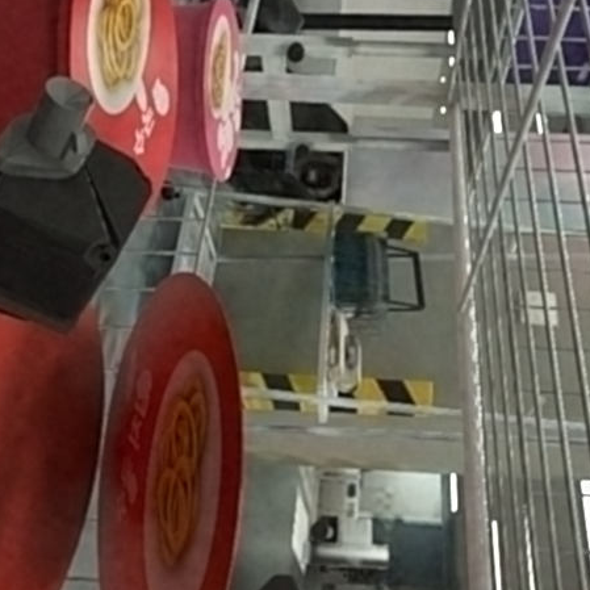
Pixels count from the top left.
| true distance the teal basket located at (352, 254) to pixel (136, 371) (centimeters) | 153.1 |
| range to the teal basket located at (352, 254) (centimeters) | 173.1 |
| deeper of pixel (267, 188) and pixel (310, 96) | pixel (267, 188) |
